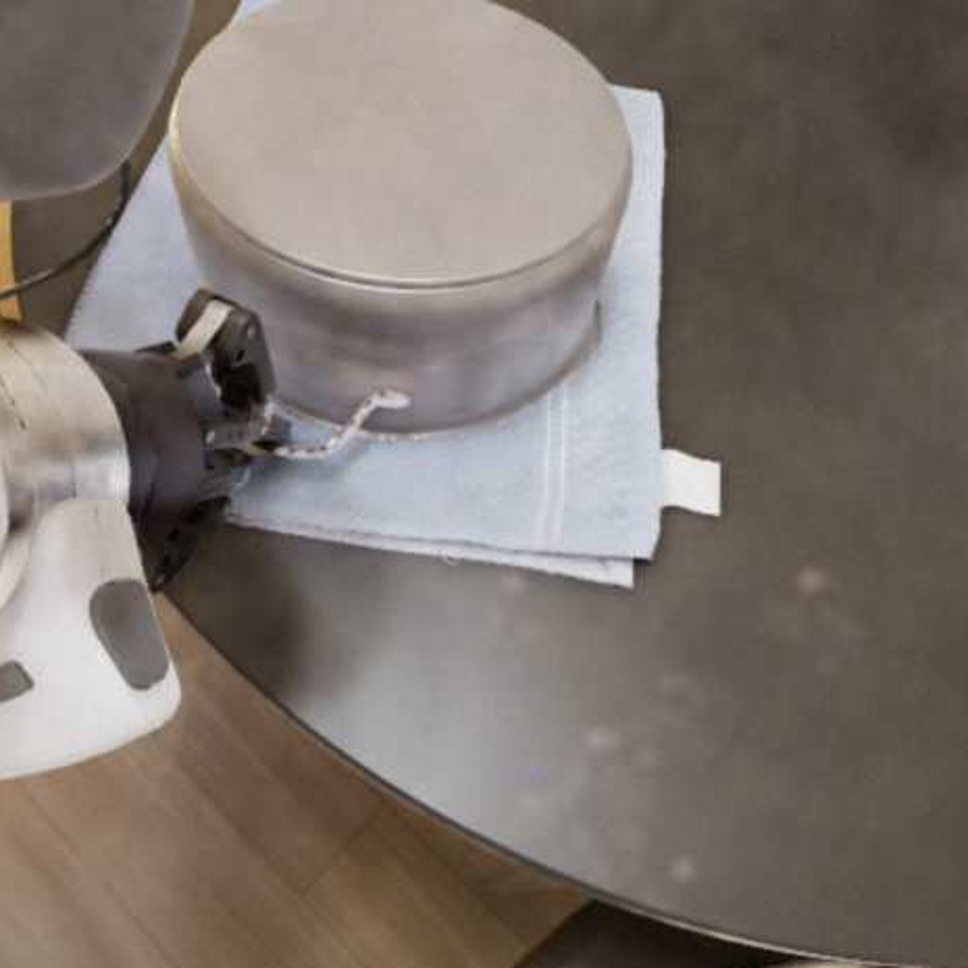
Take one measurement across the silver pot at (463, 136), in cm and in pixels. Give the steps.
True size ≈ 21.8 cm
Edges: (189, 246), (632, 176)
Size in pixels = sqrt((632 - 189)^2 + (246 - 176)^2) = 448 px
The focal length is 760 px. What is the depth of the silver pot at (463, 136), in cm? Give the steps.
Distance from the camera = focal length * true size / size in pixels = 760 * 21.8 / 448 = 37.0 cm
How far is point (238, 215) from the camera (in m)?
0.34
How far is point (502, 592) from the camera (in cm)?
38.7
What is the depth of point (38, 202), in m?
0.48
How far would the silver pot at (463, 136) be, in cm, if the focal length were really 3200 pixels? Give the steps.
Distance from the camera = focal length * true size / size in pixels = 3200 * 21.8 / 448 = 155.7 cm
